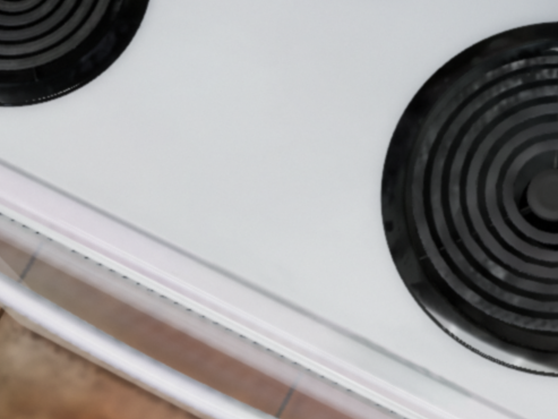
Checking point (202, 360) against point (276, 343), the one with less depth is point (276, 343).
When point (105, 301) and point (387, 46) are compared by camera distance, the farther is point (105, 301).
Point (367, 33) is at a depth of 1.2 m.
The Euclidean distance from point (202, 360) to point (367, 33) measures 0.4 m.
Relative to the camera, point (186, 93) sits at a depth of 1.2 m.
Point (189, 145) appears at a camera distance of 1.2 m.
